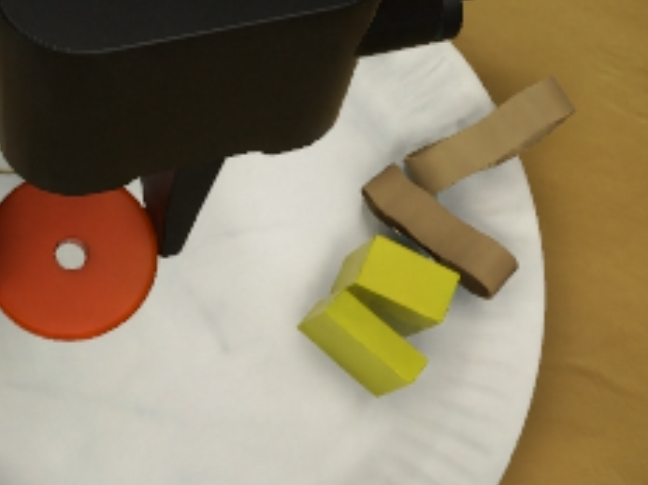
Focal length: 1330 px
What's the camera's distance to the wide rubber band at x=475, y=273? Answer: Approx. 387mm
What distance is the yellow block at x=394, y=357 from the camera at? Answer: Approx. 374mm
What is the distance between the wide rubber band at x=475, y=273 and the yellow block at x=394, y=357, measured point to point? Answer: Approx. 36mm
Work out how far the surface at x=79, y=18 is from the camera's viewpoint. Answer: Approx. 146mm
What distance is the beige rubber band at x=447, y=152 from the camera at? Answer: Approx. 394mm
